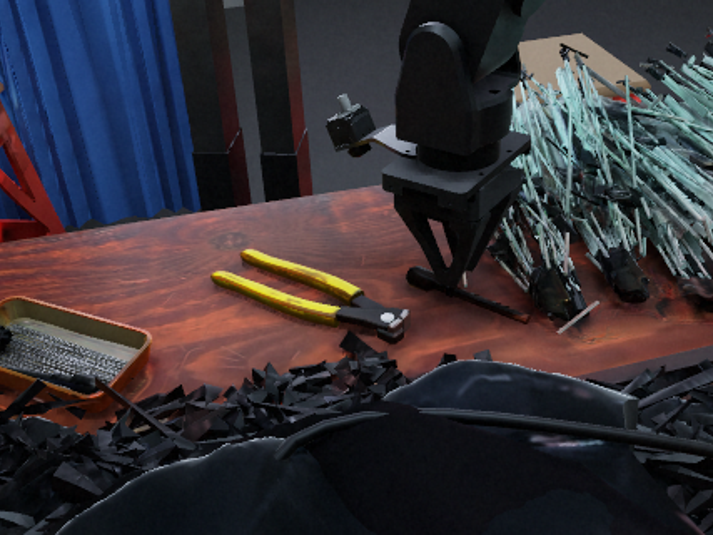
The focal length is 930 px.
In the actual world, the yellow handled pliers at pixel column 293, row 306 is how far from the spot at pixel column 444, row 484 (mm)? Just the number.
336
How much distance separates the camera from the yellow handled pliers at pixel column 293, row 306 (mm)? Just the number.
696
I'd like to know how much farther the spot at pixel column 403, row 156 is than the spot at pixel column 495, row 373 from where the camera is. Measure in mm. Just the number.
205
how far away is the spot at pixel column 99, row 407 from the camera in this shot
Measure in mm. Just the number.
617
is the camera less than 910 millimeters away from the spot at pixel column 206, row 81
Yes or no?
No.
